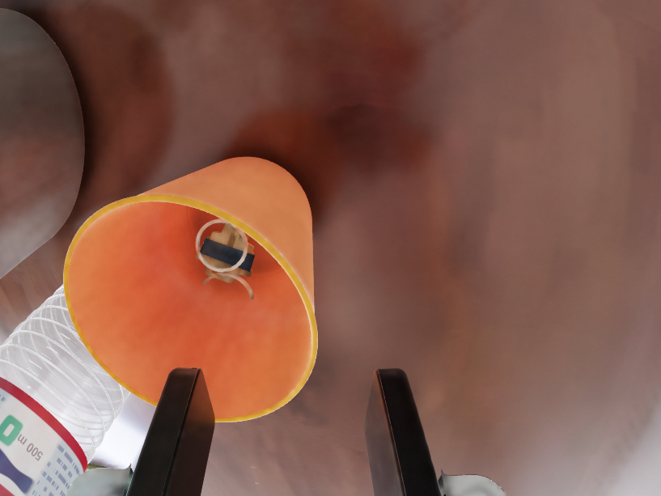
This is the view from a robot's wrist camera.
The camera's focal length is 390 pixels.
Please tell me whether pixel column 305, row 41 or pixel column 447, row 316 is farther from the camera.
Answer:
pixel column 447, row 316
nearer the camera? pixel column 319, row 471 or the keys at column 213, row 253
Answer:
the keys at column 213, row 253
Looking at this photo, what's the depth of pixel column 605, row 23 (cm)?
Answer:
12.2cm
